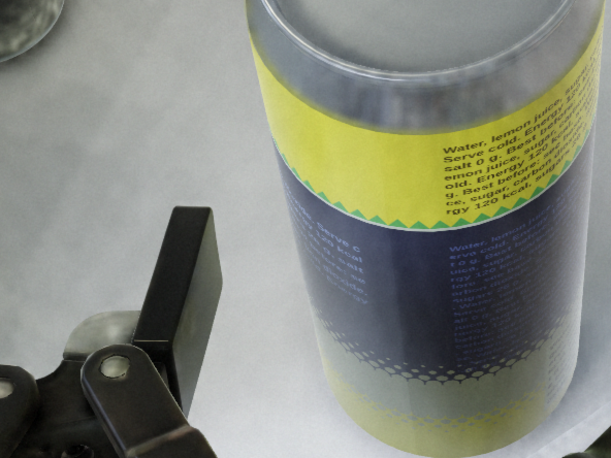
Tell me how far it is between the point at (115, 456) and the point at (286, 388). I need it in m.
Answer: 0.108
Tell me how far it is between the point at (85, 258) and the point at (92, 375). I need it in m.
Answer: 0.137
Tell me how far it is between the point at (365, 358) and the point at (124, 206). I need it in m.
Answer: 0.103
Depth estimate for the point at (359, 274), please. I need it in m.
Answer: 0.304
